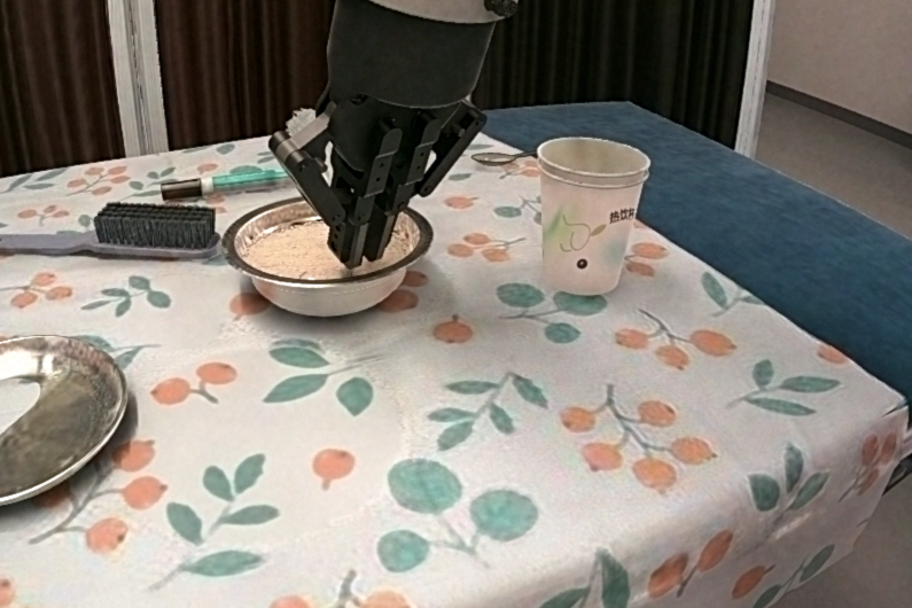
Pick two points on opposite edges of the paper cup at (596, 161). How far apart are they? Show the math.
True span ~ 6.9 cm
Opposite edges: (537, 154), (648, 168)
Span in the image = sqrt((648 - 537)**2 + (168 - 154)**2) = 112 px
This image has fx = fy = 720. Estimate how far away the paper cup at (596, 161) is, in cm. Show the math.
Distance = focal length * true span / span in the image = 720 * 6.9 / 112 = 44.4 cm
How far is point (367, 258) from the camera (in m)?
0.427
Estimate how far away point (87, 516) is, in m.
0.275
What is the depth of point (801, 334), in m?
0.406
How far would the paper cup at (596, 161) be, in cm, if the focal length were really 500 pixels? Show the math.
Distance = focal length * true span / span in the image = 500 * 6.9 / 112 = 30.8 cm
